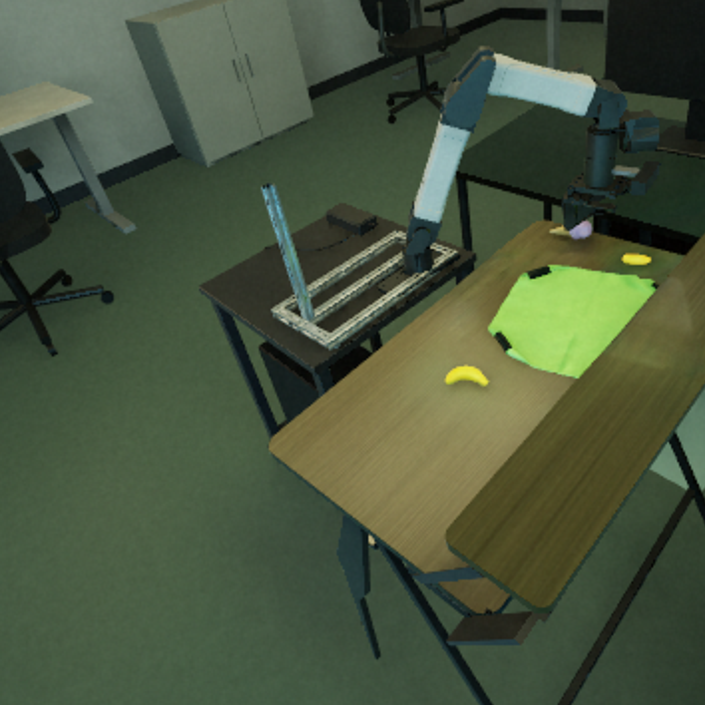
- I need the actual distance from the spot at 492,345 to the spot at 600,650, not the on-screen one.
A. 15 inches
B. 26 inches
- B
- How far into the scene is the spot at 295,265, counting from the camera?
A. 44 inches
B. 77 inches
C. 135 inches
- A
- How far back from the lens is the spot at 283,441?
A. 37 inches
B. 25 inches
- A
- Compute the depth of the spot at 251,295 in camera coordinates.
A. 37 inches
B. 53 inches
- B
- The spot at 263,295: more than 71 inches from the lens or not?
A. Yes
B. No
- B
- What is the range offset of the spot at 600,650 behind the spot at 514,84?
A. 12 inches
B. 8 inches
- B
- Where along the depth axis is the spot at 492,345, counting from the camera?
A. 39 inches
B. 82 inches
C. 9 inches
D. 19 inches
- A
